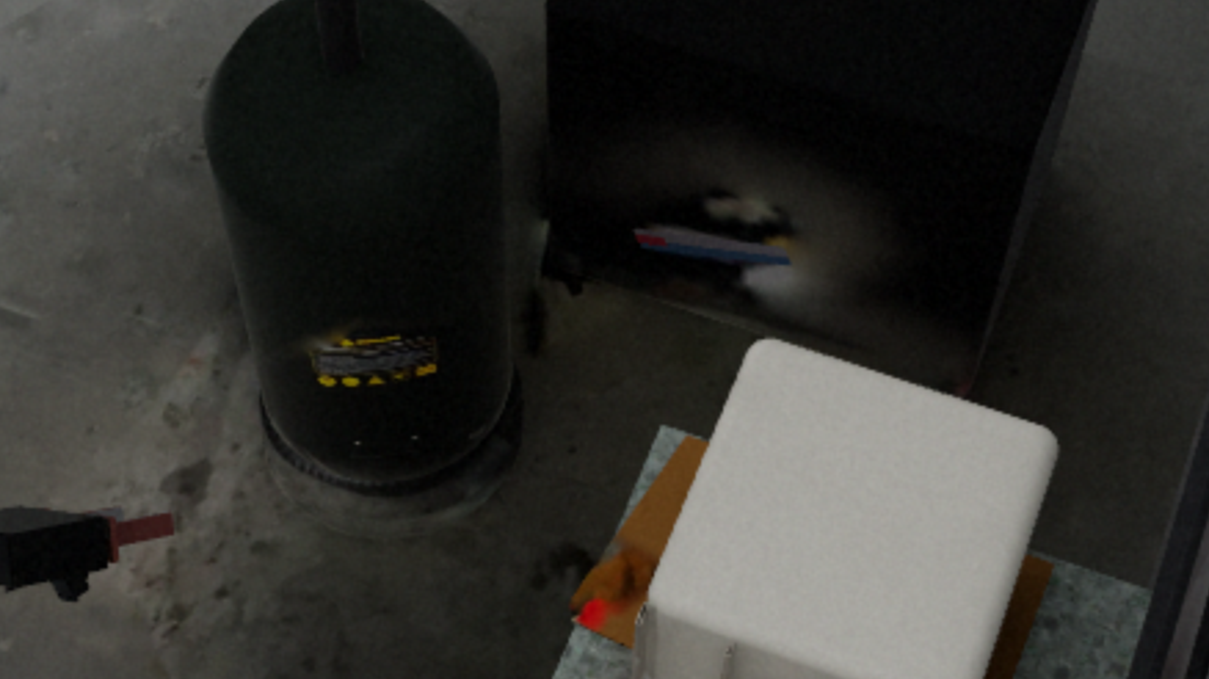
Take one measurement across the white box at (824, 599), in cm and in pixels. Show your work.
Actual span ≈ 31.6 cm
Edge pixels: (665, 547), (990, 655)
Apparent span = sqrt((990 - 665)^2 + (655 - 547)^2) = 342 px
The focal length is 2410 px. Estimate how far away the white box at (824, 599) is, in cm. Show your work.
Distance from the camera = focal length * actual span / apparent span = 2410 * 31.6 / 342 = 222.7 cm
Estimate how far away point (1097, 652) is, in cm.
254.0
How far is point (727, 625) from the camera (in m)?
2.264
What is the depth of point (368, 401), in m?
3.317
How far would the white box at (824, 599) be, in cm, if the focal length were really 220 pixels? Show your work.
Distance from the camera = focal length * actual span / apparent span = 220 * 31.6 / 342 = 20.3 cm
